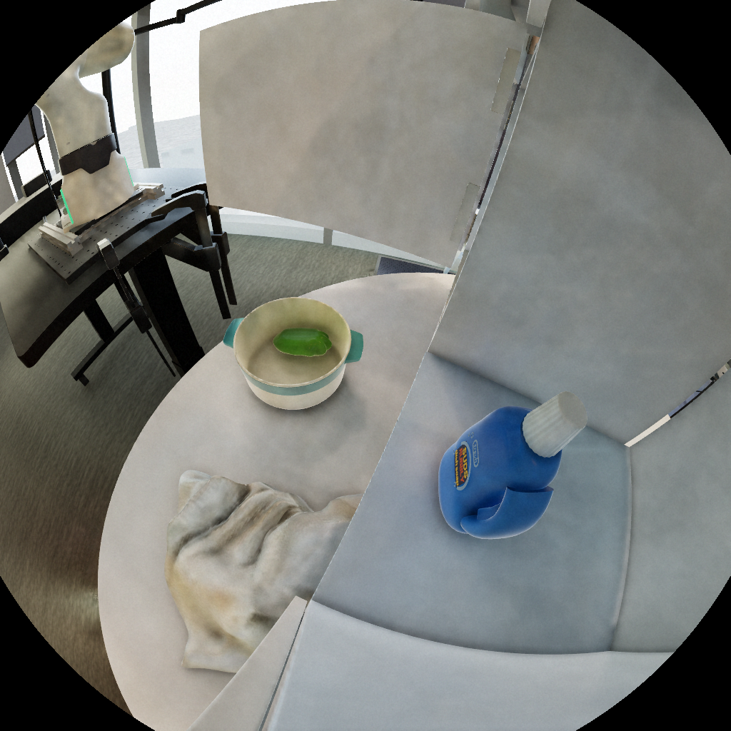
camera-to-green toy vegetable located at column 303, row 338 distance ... 13.0 inches.
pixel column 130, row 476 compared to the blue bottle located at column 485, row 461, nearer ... The blue bottle located at column 485, row 461.
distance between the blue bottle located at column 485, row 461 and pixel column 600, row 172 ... 7.4 inches.
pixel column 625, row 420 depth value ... 8.7 inches.
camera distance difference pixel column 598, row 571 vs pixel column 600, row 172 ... 1.9 inches.
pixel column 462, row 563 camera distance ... 6.5 inches.
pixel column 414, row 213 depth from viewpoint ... 7.0 inches.
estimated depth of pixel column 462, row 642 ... 5.0 inches.
